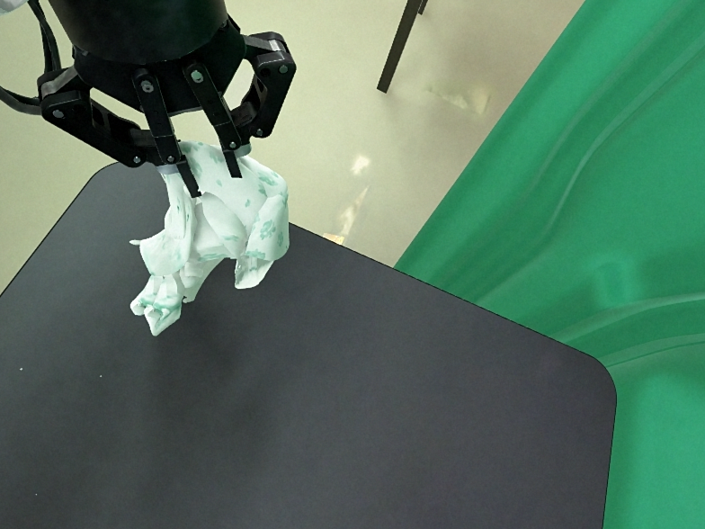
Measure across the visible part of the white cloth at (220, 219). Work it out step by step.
Actual size ≈ 14.4 cm
Endpoints: (172, 323), (249, 157)
Size in pixels = √((249 - 172)² + (323 - 157)²) = 183 px
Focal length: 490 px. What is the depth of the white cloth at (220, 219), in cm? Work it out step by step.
Depth = focal length × actual size / size in pixels = 490 × 14.4 / 183 = 38.6 cm
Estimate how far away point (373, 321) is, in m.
0.580
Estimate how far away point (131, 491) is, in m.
0.448
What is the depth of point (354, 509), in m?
0.502
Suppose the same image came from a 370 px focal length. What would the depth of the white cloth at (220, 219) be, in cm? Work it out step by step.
Depth = focal length × actual size / size in pixels = 370 × 14.4 / 183 = 29.1 cm
